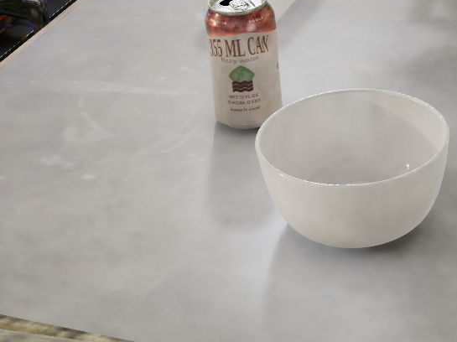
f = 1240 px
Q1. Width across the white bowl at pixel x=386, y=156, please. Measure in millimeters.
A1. 143 millimeters.

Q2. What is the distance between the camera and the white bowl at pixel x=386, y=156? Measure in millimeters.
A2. 1063 millimeters.

